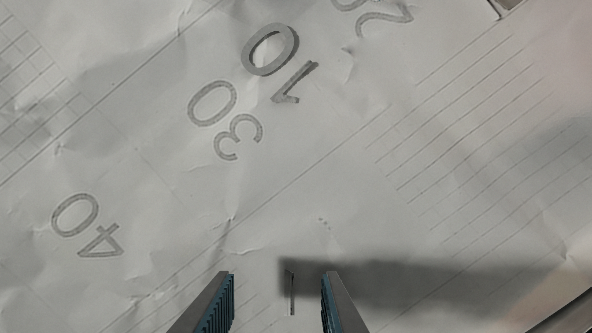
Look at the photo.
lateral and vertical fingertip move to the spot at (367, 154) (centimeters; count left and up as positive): (-5, +7)
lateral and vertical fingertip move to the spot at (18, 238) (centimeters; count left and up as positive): (+15, +2)
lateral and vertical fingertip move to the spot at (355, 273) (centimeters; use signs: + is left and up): (-4, +0)
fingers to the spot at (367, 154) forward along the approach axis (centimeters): 2
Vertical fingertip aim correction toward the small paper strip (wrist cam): down
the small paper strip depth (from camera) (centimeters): 17
